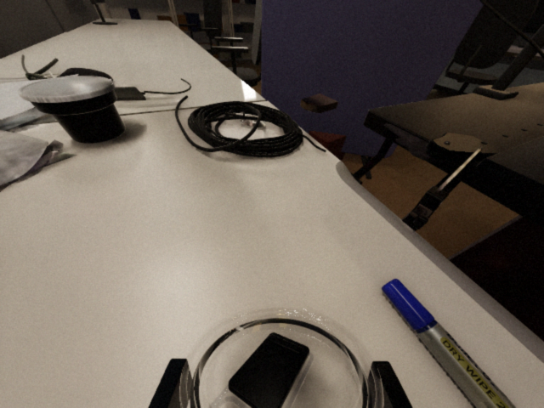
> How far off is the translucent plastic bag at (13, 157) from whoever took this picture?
approx. 25.5 cm
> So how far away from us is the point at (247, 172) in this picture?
approx. 28.2 cm
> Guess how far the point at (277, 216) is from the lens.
approx. 22.6 cm
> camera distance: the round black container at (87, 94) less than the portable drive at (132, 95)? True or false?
true
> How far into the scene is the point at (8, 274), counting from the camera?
approx. 16.4 cm
